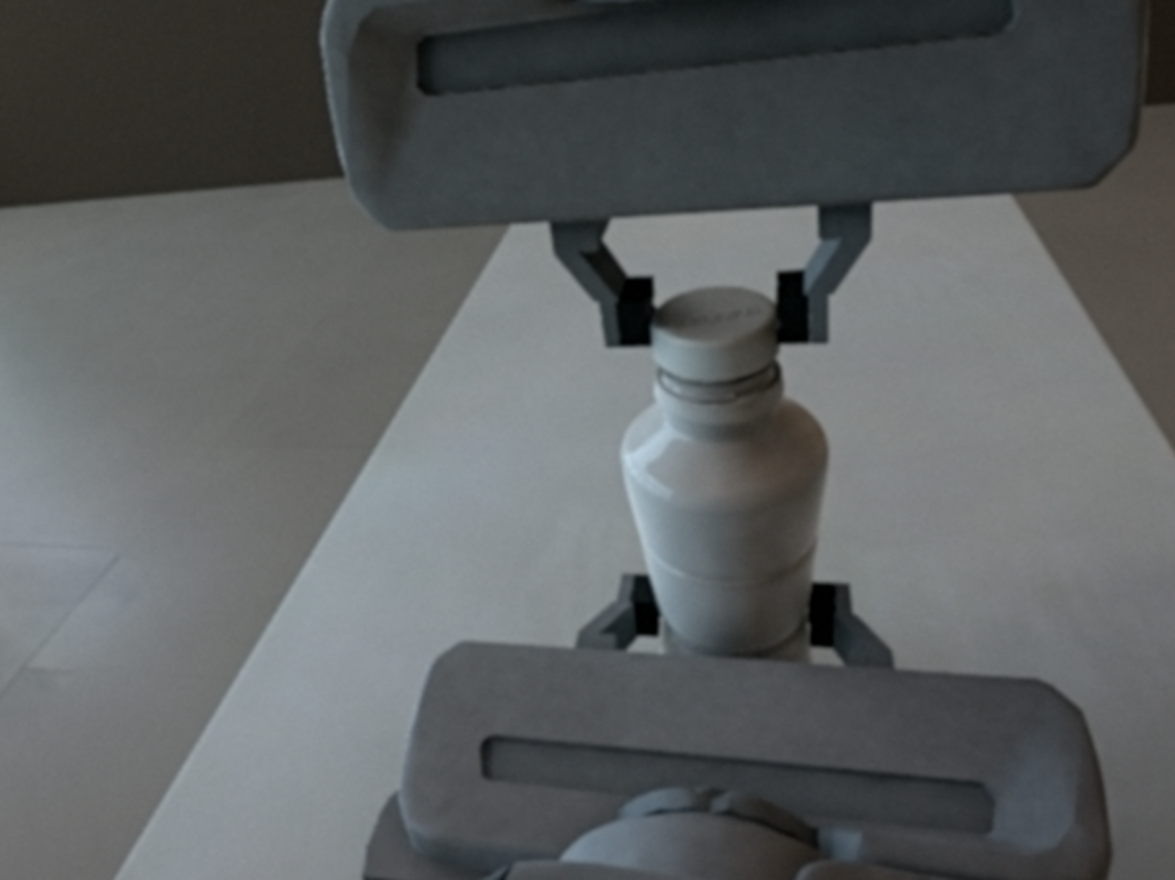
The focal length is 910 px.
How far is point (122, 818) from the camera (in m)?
1.209
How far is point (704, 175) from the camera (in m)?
0.236
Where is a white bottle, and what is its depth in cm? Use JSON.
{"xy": [739, 586], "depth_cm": 29.1}
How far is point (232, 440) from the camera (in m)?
2.008
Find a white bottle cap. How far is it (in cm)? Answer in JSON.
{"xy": [682, 342], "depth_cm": 26.5}
